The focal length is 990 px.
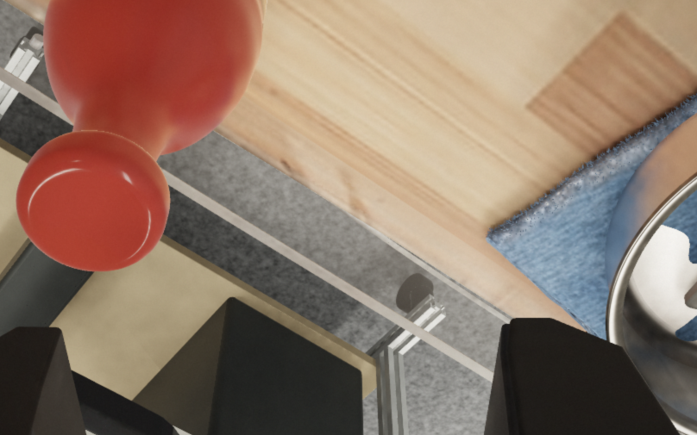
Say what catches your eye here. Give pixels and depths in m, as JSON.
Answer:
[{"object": "red sauce bottle", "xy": [157, 63], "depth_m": 0.134}, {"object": "blue cloth", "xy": [578, 217], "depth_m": 0.243}]

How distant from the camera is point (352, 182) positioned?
0.245 metres

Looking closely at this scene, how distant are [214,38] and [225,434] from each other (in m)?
0.688

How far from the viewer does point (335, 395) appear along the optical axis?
92.6 cm

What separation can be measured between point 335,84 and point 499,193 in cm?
5.1

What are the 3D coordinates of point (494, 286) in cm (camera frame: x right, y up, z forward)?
(3.9, -1.8, 26.5)

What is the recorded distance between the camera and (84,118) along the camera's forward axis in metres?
0.125

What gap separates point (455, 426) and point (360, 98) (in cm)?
97.3

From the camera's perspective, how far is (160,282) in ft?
3.017

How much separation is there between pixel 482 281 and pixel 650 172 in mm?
58

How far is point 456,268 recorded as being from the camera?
10.28 inches

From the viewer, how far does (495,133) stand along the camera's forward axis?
23.8 cm

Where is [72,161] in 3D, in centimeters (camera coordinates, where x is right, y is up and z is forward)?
(-3.1, 0.6, 11.1)

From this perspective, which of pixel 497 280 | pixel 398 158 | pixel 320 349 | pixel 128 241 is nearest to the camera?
pixel 128 241

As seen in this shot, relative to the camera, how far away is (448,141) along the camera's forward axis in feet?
0.784

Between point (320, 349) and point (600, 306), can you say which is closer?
point (600, 306)

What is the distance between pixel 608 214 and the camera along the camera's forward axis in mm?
242

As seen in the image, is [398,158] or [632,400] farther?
[398,158]
